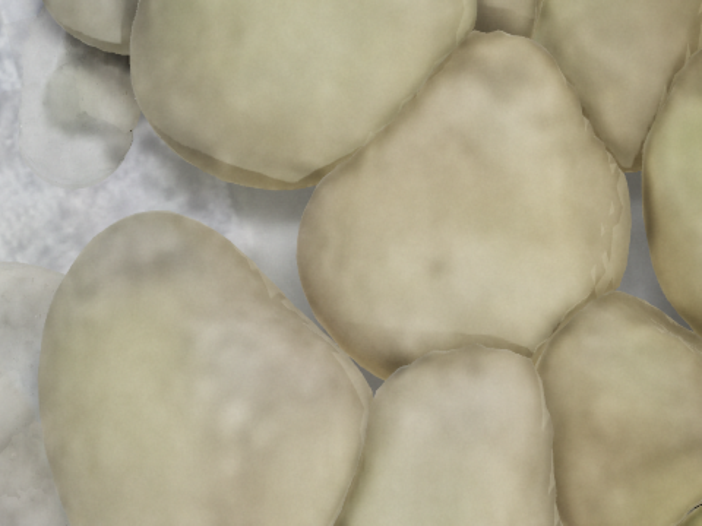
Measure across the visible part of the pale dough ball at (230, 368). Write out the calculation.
Real size ≈ 6.2 cm
Opposite edges: (38, 368), (358, 368)
Apparent size = 358 - 38 = 320 px
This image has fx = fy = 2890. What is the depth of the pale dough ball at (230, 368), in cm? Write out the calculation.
Distance from the camera = focal length · real size / apparent size = 2890 · 6.2 / 320 = 56.0 cm
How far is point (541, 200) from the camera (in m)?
0.56
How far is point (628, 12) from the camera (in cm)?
56.3
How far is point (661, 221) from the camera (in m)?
0.57
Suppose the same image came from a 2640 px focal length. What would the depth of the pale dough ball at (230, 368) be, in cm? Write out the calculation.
Distance from the camera = focal length · real size / apparent size = 2640 · 6.2 / 320 = 51.1 cm
